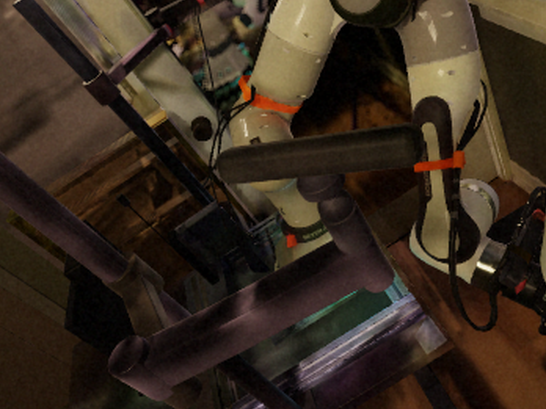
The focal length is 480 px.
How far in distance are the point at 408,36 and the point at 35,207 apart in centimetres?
54.3

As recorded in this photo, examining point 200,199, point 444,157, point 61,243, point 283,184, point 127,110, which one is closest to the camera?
point 61,243

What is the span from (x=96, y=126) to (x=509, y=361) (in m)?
1.452

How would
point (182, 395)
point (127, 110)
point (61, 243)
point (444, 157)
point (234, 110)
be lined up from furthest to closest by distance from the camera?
point (127, 110), point (234, 110), point (444, 157), point (61, 243), point (182, 395)

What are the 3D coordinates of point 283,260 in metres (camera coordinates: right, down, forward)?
(0.024, 0.123, 1.051)

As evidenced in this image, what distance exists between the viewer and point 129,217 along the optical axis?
1623 mm

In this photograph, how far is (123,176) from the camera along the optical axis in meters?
1.497

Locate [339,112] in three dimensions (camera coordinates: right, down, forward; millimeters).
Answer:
(228, -313, 1620)

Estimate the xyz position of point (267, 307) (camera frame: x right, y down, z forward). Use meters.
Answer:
(-0.004, 0.093, 0.435)

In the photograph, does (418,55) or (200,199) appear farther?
(200,199)

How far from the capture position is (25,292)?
1.704 meters

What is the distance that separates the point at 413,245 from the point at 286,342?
1.254ft

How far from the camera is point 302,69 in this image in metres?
0.784

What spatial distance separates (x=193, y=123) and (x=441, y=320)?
3.575ft

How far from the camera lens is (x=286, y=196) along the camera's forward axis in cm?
91.3

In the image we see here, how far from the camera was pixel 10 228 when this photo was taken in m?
1.570

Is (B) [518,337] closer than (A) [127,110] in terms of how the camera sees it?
No

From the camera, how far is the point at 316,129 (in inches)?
64.37

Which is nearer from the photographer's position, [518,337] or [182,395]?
[182,395]

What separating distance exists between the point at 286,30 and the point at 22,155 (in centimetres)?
102.3

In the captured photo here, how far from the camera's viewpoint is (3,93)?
135.3 centimetres

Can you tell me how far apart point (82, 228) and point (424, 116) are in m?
0.481

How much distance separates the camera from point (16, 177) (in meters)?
0.528
